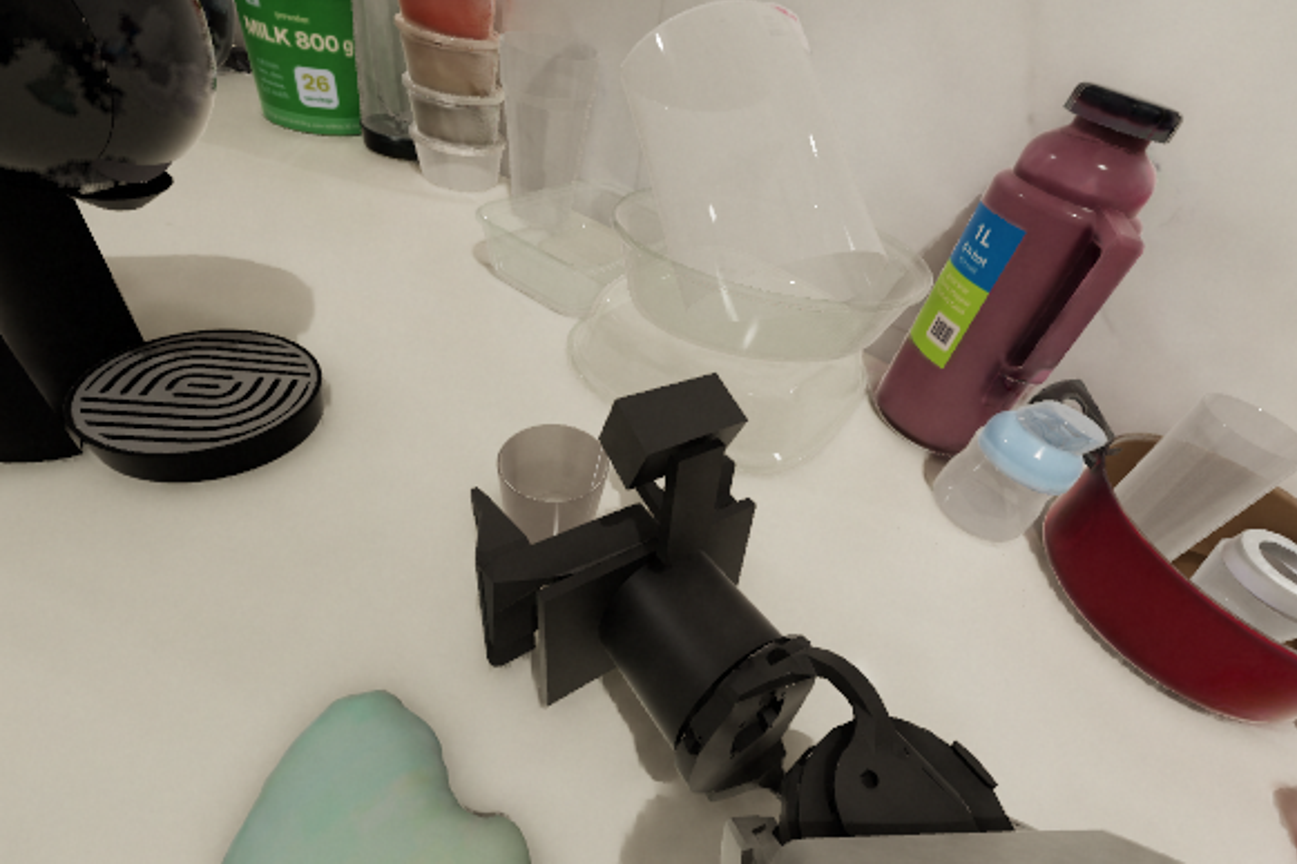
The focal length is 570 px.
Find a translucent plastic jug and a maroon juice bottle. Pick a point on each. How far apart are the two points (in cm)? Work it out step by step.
Translucent plastic jug: at (742, 188), depth ≈ 34.5 cm
Maroon juice bottle: at (1081, 215), depth ≈ 34.3 cm
Offset across the image ≈ 20.6 cm
Depth offset = 34.5 − 34.3 = 0.2 cm
Distance = √(offset across the image² + depth offset²) = √(20.6² + 0.2²) = 20.6 cm
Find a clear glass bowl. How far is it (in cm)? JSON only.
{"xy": [856, 322], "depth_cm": 37.5}
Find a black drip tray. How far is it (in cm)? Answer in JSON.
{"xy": [161, 389], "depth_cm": 30.7}
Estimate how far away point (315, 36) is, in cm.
58.5
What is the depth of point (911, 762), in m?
0.164
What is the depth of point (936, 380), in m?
0.434
